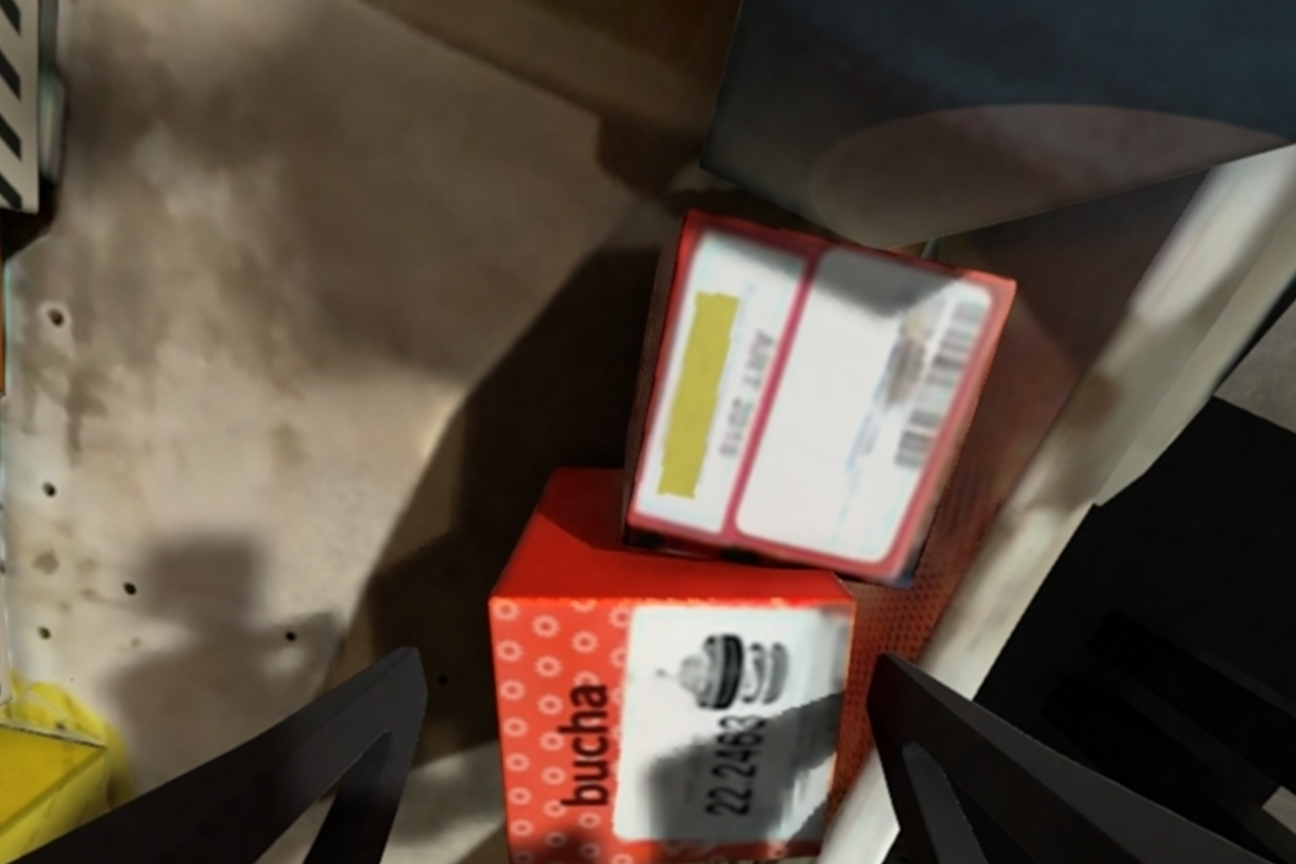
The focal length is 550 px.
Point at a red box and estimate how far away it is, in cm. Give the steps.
Position in the image: (670, 671)
Edge pixels: (494, 667), (848, 667)
Apparent size = 848 - 494 = 354 px
Real size: about 6.0 cm
Distance = focal length * real size / apparent size = 550 * 6.0 / 354 = 9.3 cm
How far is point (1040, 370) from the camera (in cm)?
10.9
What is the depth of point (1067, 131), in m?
0.07
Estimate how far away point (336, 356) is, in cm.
17.4
